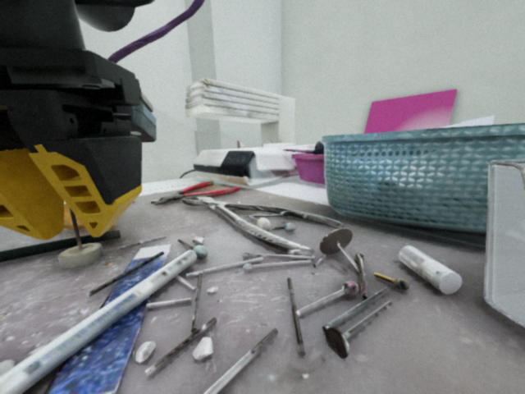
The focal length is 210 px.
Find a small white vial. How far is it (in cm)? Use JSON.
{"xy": [433, 269], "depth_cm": 10.6}
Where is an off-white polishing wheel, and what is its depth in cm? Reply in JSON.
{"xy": [78, 256], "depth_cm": 13.5}
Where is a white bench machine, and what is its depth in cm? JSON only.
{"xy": [230, 167], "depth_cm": 37.2}
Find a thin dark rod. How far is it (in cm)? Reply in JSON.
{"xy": [200, 276], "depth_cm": 11.9}
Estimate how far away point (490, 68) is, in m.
0.36
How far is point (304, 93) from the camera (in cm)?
62.8
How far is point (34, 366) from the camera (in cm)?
6.5
